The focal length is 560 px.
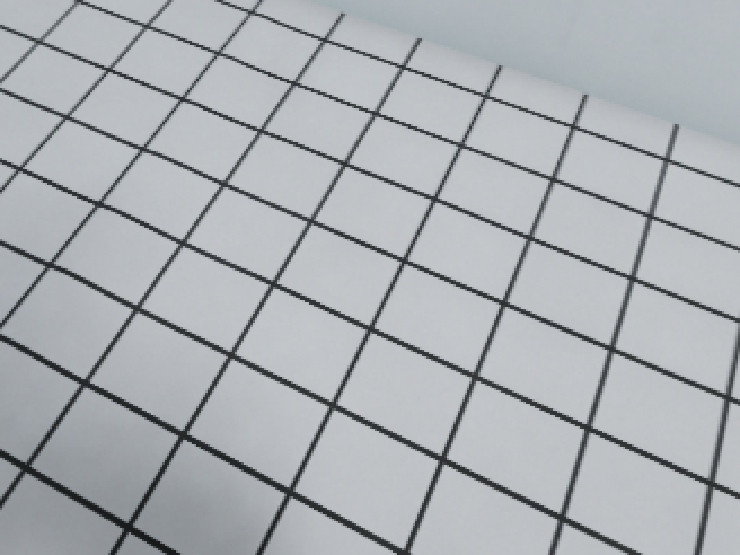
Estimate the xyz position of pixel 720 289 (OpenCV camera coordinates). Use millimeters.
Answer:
(155, 9, 289)

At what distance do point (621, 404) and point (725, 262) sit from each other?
9.6cm

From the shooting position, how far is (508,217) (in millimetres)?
293

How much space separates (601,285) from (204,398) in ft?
0.612

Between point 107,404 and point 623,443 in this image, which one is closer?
point 107,404

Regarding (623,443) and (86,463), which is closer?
(86,463)

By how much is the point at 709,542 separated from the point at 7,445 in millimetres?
272

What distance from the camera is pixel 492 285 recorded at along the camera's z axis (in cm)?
27.2

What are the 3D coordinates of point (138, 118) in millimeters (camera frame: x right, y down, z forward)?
(-125, -83, 293)

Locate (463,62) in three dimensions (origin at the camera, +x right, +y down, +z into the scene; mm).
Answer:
(48, -118, 347)

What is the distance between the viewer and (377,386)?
236 mm

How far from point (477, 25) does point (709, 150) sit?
13.6 centimetres

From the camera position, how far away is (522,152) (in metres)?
0.317

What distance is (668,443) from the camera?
9.63 inches

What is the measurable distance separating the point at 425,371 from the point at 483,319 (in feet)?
0.124

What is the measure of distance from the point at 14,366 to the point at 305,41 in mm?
240

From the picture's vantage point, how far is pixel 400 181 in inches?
11.62

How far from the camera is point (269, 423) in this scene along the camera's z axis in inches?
8.65

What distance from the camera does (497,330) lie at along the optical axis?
0.851 ft

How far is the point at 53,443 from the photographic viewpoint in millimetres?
200
